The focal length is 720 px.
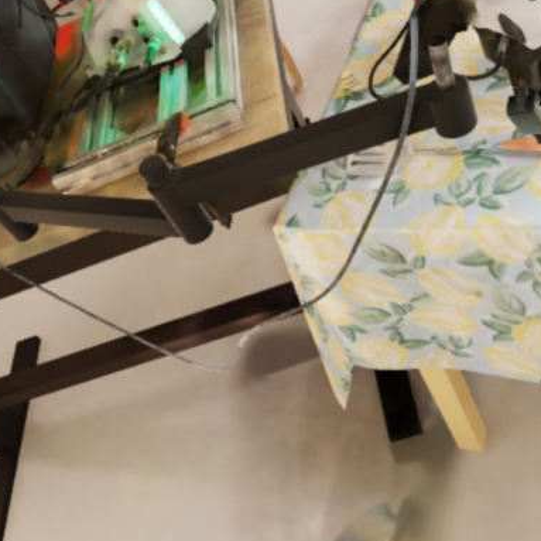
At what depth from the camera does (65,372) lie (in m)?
1.747

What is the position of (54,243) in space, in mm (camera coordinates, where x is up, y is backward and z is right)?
(38, -999, -296)

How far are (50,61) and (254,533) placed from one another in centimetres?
100.1

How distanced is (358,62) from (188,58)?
24.9 cm

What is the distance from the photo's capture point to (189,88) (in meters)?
1.038

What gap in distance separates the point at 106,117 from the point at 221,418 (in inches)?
35.00

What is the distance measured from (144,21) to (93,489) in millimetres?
1152

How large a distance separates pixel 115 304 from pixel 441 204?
4.829 feet

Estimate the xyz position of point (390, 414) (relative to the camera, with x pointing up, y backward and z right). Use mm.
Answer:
(-300, -1516, 253)

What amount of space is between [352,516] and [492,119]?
34.94 inches

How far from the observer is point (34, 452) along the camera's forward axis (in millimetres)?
1890

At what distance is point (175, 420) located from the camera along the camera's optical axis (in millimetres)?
1766

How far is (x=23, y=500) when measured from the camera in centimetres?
180.7

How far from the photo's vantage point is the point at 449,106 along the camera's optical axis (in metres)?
0.436

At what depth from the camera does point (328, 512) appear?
1.463 metres

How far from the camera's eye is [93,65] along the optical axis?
1108mm

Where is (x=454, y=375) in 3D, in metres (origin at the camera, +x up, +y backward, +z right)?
(-0.176, -1.222, 0.313)

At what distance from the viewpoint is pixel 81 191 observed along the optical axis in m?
0.998
